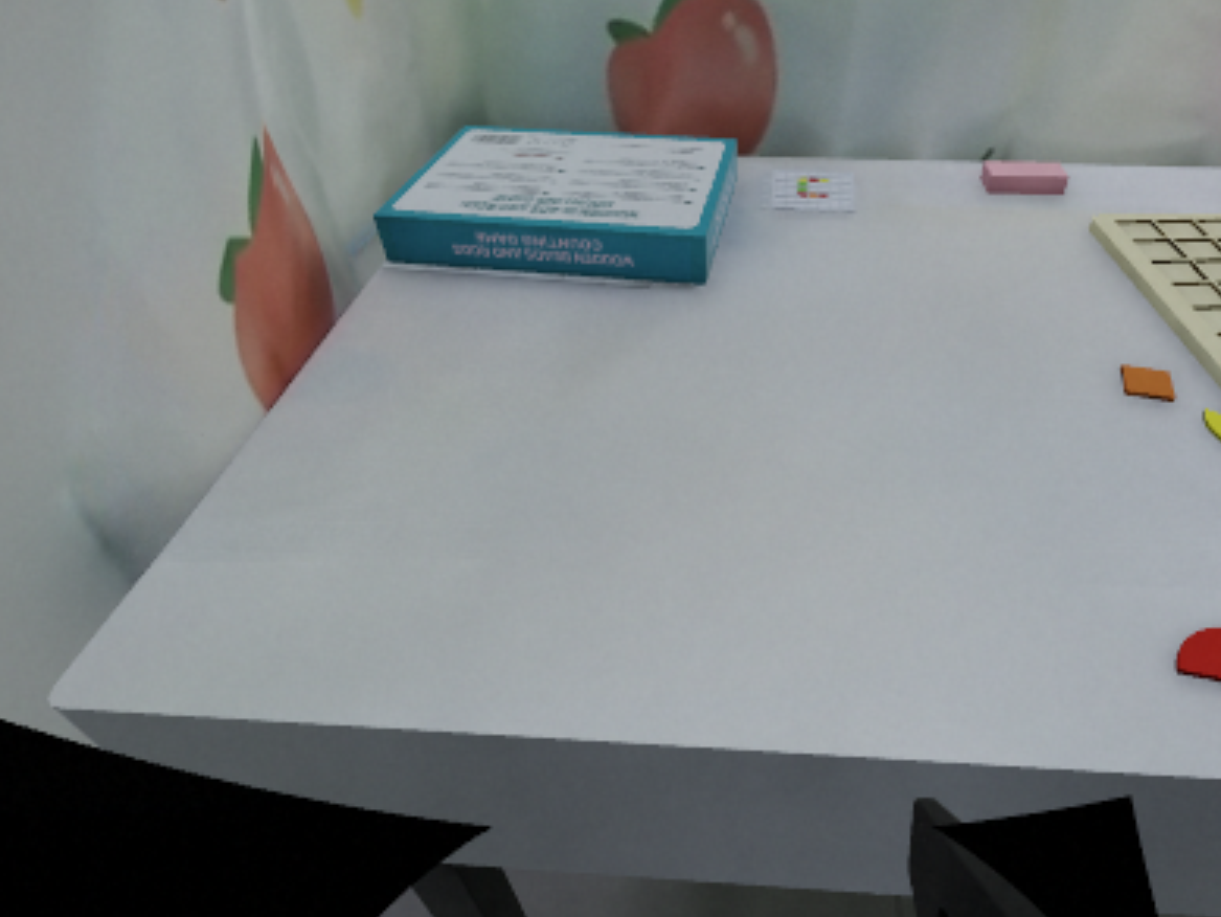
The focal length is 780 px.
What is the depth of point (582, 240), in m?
0.499
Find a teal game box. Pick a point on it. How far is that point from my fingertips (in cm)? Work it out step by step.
Where the fingertips would meet: at (622, 841), depth ~ 12.1 cm
Teal game box: at (478, 221), depth ~ 50.2 cm
Ahead = object depth - fingertip depth = 50.2 - 12.1 = 38.1 cm
Right of the fingertips ~ -13.6 cm
Down from the fingertips ~ -20.6 cm
Straight-line distance = sqrt(ahead**2 + right**2 + down**2) = sqrt(38.1**2 + (-13.6)**2 + (-20.6)**2) = 45.4 cm
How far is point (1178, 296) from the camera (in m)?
0.478
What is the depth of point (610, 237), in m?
0.494
